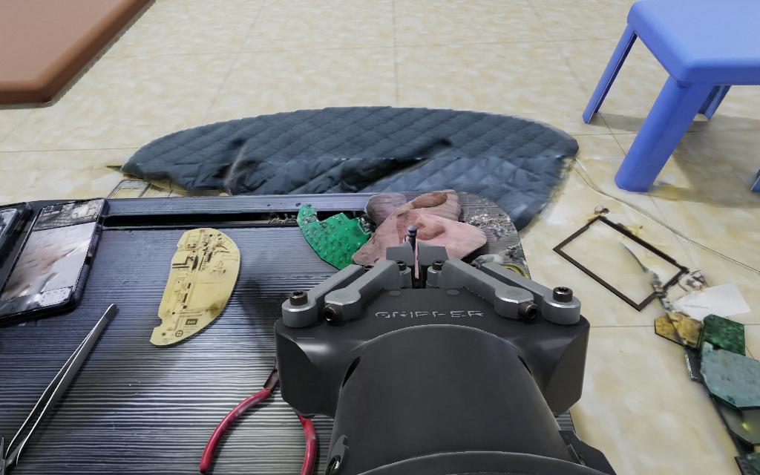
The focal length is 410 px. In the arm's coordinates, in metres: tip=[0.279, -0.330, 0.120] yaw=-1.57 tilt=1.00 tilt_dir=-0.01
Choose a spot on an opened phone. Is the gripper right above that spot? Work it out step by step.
Opened phone: at (42, 279)
Where the gripper would land: (409, 323)
Offset right in the picture ≈ -0.353 m
Offset up in the picture ≈ 0.080 m
Picture right, in the arm's axes = (cos(yaw), sin(yaw)) = (cos(-1.57), sin(-1.57)) = (0.001, -1.000)
Picture up, in the arm's axes = (-sin(yaw), cos(yaw)) = (1.000, 0.001)
Move = offset right · picture right + offset up · picture up = -0.353 · (0.001, -1.000) + 0.080 · (1.000, 0.001) = (0.080, 0.353) m
Target = tip + move = (0.279, -0.330) + (0.080, 0.353) = (0.359, 0.023) m
Distance to move = √(0.080² + 0.353²) = 0.362 m
Lined up (within 0.02 m)? 0.362 ≥ 0.02, so no
